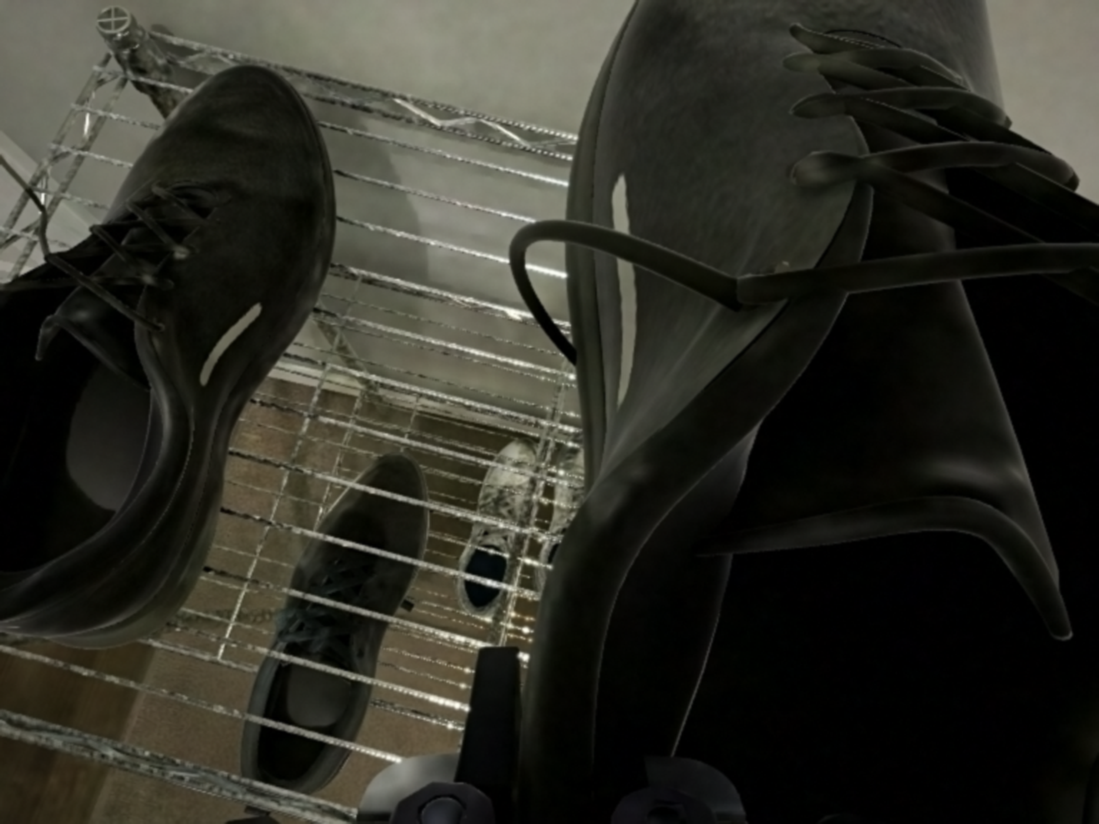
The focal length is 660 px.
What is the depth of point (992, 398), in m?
0.084
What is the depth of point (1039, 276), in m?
0.111
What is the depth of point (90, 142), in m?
0.426
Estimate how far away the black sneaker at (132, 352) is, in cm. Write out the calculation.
Actual size ≈ 28.7 cm
Opposite edges: (13, 633), (256, 64)
Size in the image = √((256 - 13)² + (633 - 64)²) = 619 px
Distance = focal length × actual size / size in the image = 660 × 28.7 / 619 = 30.6 cm
